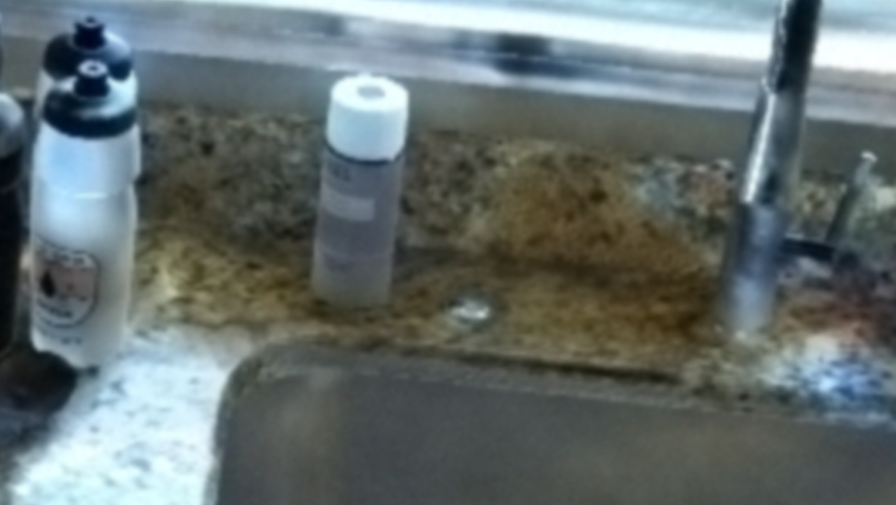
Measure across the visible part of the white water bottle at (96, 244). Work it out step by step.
Actual span ≈ 7.3 cm
Edges: (33, 241), (133, 247)
Span in pixels = √((133 − 33)² + (247 − 241)²) = 100 px
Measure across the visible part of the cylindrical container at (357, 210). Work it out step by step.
Actual span ≈ 18.3 cm
Edges: (347, 307), (372, 77)
Span in pixels = √((372 − 347)² + (307 − 77)²) = 231 px
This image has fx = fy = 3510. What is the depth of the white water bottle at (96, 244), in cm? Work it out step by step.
Distance = focal length × actual span / span in pixels = 3510 × 7.3 / 100 = 256.2 cm
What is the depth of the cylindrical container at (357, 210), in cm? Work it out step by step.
Distance = focal length × actual span / span in pixels = 3510 × 18.3 / 231 = 278.1 cm
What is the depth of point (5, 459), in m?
2.52
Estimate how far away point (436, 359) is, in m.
2.68
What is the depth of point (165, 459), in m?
2.53
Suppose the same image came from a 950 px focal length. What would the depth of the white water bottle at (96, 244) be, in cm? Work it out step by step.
Distance = focal length × actual span / span in pixels = 950 × 7.3 / 100 = 69.3 cm
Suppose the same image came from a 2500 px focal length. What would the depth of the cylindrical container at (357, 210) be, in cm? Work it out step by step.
Distance = focal length × actual span / span in pixels = 2500 × 18.3 / 231 = 198.1 cm
